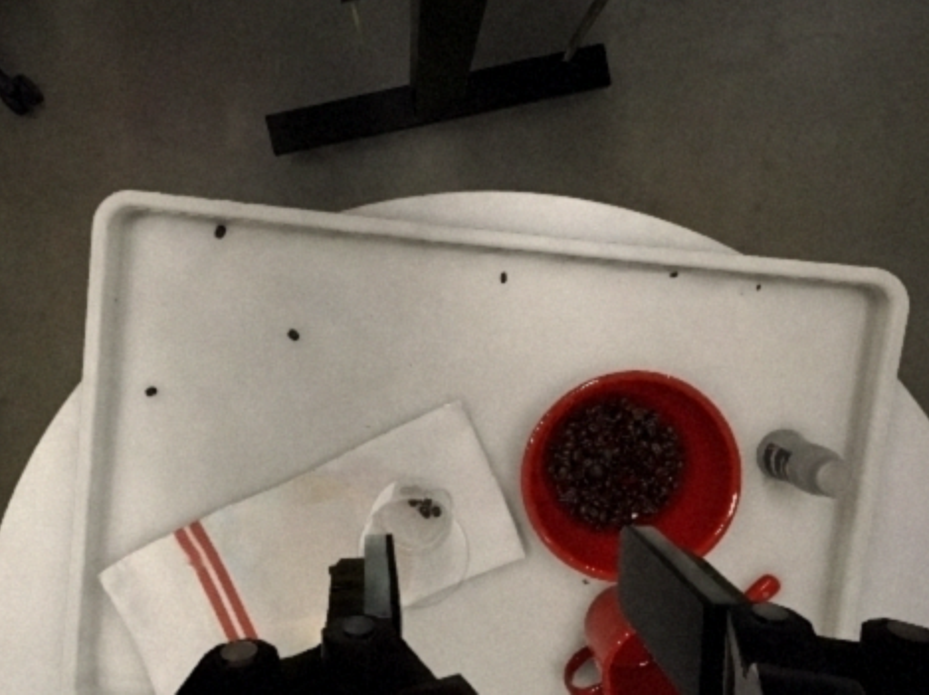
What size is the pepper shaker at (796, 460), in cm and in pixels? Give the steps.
Real size ~ 7.5 cm
Edge pixels: (760, 443), (851, 488)
Apparent size = sqrt((851 - 760)**2 + (488 - 443)**2) = 102 px
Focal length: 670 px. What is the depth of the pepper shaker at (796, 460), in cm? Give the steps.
Depth = focal length * real size / apparent size = 670 * 7.5 / 102 = 49.3 cm
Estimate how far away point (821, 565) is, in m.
0.562
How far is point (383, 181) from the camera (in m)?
1.273
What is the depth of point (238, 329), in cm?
56.7
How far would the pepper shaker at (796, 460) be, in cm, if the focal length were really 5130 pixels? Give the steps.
Depth = focal length * real size / apparent size = 5130 * 7.5 / 102 = 377.2 cm
